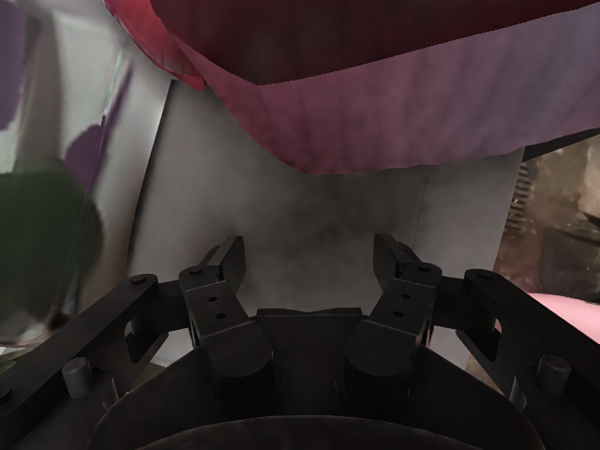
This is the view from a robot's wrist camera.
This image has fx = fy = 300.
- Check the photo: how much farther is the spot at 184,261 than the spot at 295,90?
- 5.8 inches
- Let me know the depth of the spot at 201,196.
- 7.8 inches
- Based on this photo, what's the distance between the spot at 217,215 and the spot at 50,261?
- 4.0 inches
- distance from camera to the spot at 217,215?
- 7.7 inches
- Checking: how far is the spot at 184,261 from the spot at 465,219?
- 7.5 inches
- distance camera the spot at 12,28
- 6.5 inches
